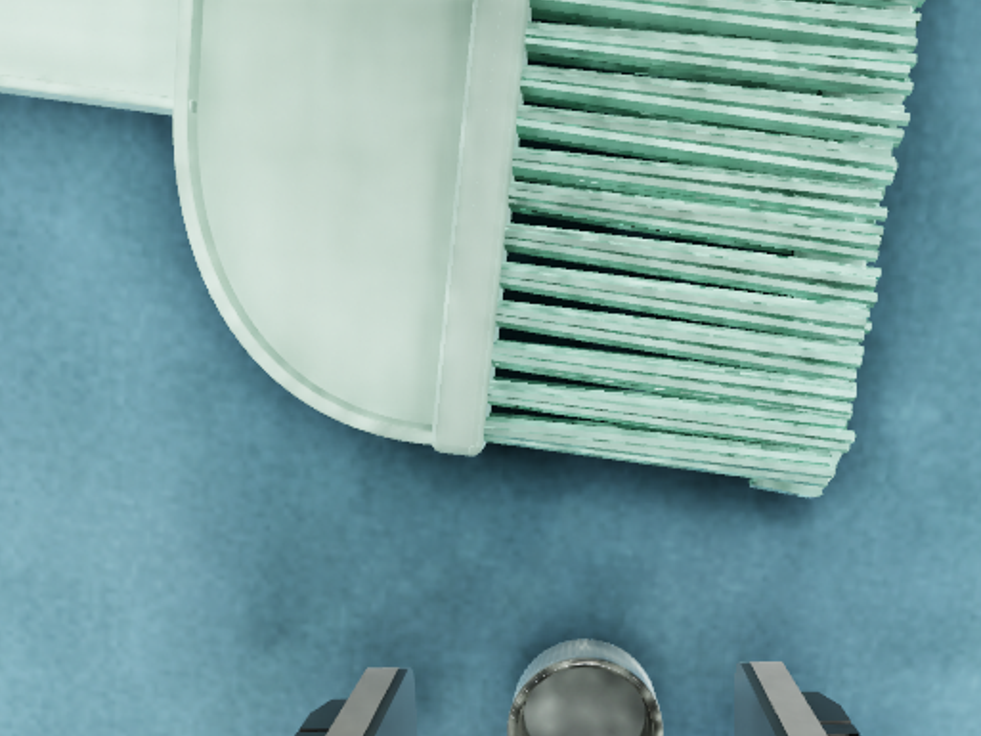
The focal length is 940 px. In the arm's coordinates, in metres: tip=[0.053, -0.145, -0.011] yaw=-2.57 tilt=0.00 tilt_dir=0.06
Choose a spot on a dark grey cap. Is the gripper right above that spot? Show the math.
Dark grey cap: at (555, 729)
Where the gripper would land: (575, 688)
Gap right in the picture ≈ -0.003 m
Gap up in the picture ≈ -0.007 m
Picture right, in the arm's axes = (cos(yaw), sin(yaw)) = (cos(-2.57), sin(-2.57)) = (-0.841, -0.541)
Picture up, in the arm's axes = (-sin(yaw), cos(yaw)) = (0.541, -0.841)
Move = gap right · picture right + gap up · picture up = -0.003 · (-0.841, -0.541) + (-0.007) · (0.541, -0.841) = (-0.001, 0.008) m
Target = tip + move = (0.053, -0.145) + (-0.001, 0.008) = (0.052, -0.137) m
Length of the move = √((-0.001)² + 0.008²) = 0.008 m
Lined up (within 0.02 m)? 0.008 < 0.02, so yes
